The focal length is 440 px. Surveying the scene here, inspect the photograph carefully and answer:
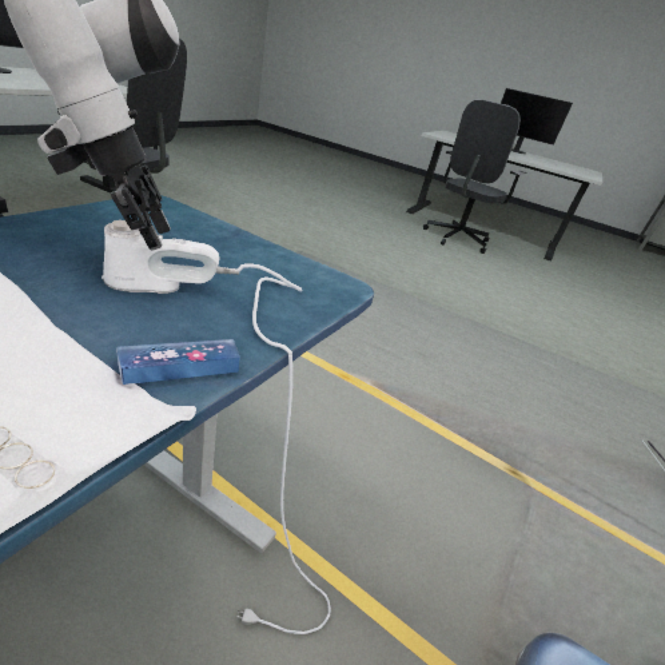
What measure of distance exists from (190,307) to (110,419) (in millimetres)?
287

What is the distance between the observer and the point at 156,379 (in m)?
0.567

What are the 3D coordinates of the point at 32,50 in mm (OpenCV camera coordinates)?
(-380, -348, 545)

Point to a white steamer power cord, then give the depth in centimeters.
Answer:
[246,620], 104.1 centimeters

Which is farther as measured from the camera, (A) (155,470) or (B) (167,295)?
(A) (155,470)

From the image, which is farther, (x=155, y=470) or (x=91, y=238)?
(x=155, y=470)

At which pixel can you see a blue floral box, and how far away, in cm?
[171,366], 56.6 cm

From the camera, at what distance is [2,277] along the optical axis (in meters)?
0.693

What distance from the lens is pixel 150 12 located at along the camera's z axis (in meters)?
0.605

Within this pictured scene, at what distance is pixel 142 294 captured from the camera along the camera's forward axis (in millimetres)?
745

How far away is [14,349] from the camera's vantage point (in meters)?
0.558

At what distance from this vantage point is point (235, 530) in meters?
1.237

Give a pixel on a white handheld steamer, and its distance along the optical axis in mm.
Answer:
[142, 265], 733 mm

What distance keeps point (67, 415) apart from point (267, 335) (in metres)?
0.320

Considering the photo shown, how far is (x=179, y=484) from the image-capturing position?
51.79 inches

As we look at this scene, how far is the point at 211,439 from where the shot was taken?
3.930ft

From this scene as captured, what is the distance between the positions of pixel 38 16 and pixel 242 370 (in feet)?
1.619

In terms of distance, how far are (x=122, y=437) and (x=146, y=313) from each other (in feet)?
0.909

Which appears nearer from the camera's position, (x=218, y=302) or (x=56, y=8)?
(x=56, y=8)

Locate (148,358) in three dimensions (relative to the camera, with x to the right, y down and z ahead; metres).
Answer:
(-0.250, 0.035, 0.562)
